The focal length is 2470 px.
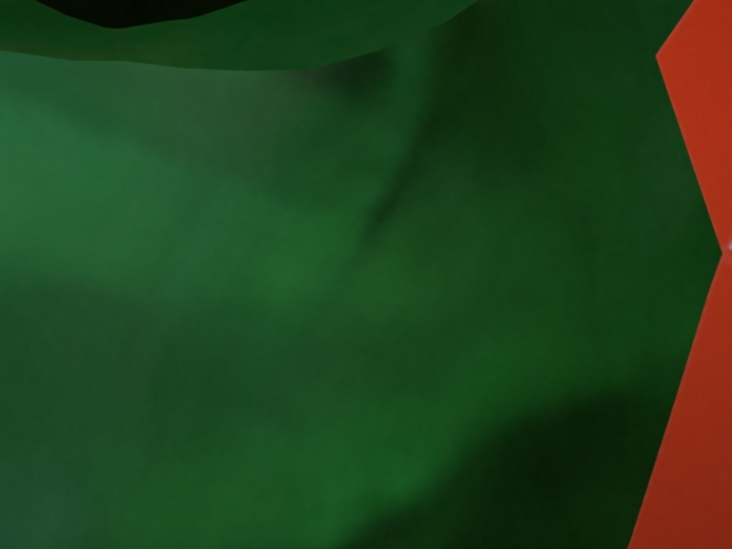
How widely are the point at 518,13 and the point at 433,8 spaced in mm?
17

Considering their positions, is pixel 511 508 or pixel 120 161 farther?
pixel 511 508

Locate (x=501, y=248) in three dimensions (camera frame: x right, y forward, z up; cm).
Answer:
(2.7, 48.5, 0.5)

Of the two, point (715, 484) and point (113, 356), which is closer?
point (715, 484)

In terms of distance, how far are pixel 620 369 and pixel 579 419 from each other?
0.044ft

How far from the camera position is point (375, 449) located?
1.621ft

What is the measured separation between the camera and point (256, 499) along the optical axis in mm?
494

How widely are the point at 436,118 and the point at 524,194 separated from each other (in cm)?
2.6

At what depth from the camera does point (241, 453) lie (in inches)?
19.30

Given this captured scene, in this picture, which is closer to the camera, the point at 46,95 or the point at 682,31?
the point at 682,31

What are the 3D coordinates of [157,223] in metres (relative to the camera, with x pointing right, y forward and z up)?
(-0.039, 0.465, 0.010)

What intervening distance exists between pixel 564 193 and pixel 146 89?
87 millimetres

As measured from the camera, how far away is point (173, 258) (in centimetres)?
46.8

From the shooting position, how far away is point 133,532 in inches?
19.36

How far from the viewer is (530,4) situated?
47.0 centimetres

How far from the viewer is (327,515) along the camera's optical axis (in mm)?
498

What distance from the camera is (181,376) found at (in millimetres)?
479

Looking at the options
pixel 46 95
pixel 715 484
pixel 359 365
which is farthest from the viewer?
pixel 359 365

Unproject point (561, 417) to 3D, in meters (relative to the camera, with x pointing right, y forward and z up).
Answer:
(0.040, 0.507, -0.029)

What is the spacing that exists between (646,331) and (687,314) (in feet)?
0.035

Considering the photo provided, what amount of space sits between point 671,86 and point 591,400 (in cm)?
19.3

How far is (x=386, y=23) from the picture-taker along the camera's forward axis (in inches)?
18.85

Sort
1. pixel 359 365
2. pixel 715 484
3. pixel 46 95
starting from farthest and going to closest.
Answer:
pixel 359 365 > pixel 46 95 > pixel 715 484
